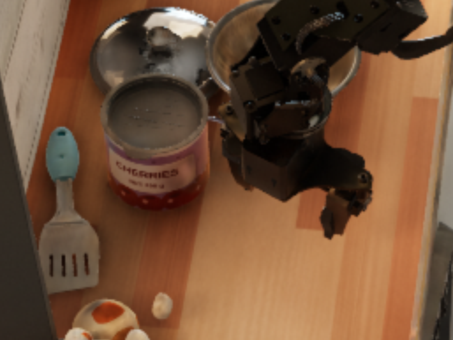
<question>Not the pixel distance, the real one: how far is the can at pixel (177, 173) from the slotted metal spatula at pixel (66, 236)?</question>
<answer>0.08m</answer>
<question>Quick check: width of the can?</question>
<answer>0.06m</answer>
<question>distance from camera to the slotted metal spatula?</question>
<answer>1.72m</answer>
